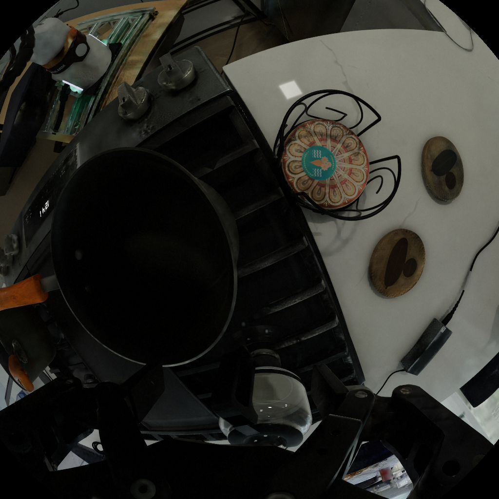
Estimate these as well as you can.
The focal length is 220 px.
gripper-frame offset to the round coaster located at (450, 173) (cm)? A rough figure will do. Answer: Right by 31 centimetres; up by 20 centimetres; forward by 7 centimetres
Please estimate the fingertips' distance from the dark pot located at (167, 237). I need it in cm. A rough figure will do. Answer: 17 centimetres
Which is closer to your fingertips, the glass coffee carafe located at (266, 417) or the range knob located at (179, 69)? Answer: The glass coffee carafe
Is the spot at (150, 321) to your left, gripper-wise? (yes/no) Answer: Yes
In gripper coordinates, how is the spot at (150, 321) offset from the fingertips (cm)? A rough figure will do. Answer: Left by 9 centimetres; up by 1 centimetre; forward by 8 centimetres
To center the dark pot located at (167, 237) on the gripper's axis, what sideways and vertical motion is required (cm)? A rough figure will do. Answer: Left by 9 centimetres; up by 10 centimetres
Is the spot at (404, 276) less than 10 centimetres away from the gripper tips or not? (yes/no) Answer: No
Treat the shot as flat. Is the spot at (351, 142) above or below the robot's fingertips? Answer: Above
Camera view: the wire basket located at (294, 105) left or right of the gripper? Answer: Right
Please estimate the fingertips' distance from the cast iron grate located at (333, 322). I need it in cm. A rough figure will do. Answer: 18 centimetres
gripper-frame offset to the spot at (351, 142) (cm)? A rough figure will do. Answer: Right by 12 centimetres; up by 20 centimetres; forward by 6 centimetres
